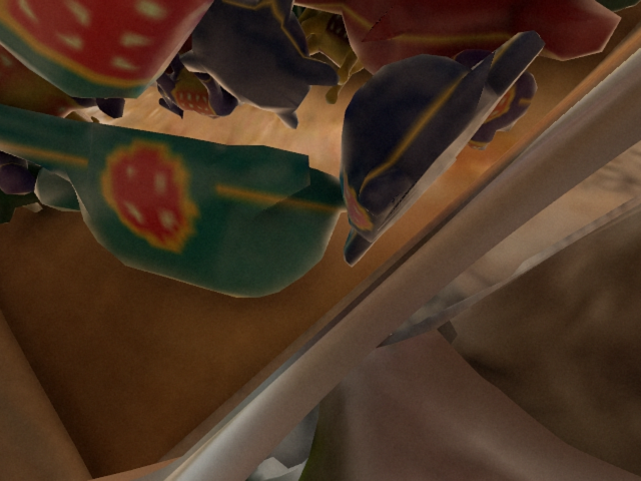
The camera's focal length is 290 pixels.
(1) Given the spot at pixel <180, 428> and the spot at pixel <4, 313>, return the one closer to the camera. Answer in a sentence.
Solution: Depth-wise, of the spot at pixel <180, 428> and the spot at pixel <4, 313>, the nearer is the spot at pixel <180, 428>.
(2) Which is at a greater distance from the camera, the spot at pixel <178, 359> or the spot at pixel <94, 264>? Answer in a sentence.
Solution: As for the spot at pixel <178, 359> and the spot at pixel <94, 264>, the farther away is the spot at pixel <94, 264>.
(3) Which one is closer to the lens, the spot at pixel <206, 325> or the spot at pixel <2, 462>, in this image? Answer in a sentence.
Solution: Comparing the spot at pixel <206, 325> and the spot at pixel <2, 462>, the smaller distance from the camera belongs to the spot at pixel <2, 462>.
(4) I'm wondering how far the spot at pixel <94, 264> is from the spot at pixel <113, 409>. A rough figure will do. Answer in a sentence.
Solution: A string stretched from the spot at pixel <113, 409> to the spot at pixel <94, 264> would measure 4 cm.
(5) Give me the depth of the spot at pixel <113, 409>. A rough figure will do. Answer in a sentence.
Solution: The spot at pixel <113, 409> is at a depth of 6 cm.
